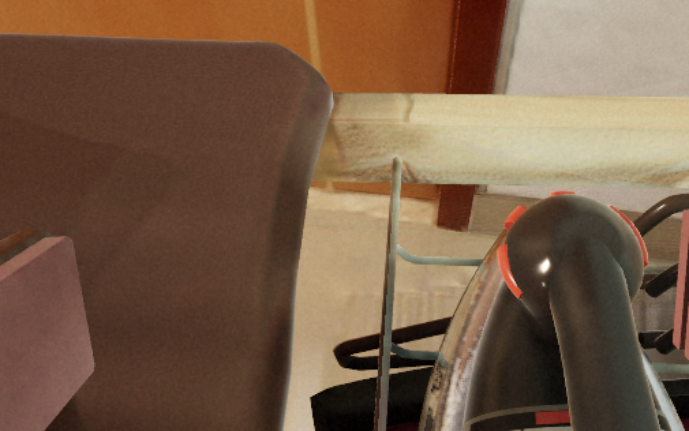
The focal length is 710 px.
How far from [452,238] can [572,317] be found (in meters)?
1.205

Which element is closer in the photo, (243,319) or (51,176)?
(243,319)

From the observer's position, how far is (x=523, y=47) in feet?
3.336

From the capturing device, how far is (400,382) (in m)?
0.417

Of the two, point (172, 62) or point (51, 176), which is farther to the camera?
point (172, 62)

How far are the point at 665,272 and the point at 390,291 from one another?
13.0cm

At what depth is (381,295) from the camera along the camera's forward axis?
1344mm

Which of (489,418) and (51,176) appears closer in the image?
(489,418)

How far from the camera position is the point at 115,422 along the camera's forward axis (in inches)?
10.28

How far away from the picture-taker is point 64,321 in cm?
9.3

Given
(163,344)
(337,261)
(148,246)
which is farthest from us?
(337,261)

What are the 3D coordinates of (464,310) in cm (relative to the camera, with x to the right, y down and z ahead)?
(5.3, 4.2, 31.2)

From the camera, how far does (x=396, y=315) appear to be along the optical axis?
1.317 m

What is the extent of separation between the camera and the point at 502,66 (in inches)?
41.51

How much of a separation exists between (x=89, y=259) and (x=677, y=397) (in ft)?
1.195

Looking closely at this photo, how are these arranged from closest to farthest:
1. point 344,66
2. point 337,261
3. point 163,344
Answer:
point 163,344
point 344,66
point 337,261

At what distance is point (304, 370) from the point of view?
1.268 metres

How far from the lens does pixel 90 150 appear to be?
0.335 metres

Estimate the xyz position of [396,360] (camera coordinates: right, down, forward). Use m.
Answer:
(0.035, 0.098, 0.479)

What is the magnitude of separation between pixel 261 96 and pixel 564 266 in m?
0.181

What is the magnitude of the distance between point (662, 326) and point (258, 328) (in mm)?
1169

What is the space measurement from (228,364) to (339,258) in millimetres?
1128

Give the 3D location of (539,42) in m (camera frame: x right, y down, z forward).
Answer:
(0.278, -0.246, 1.004)
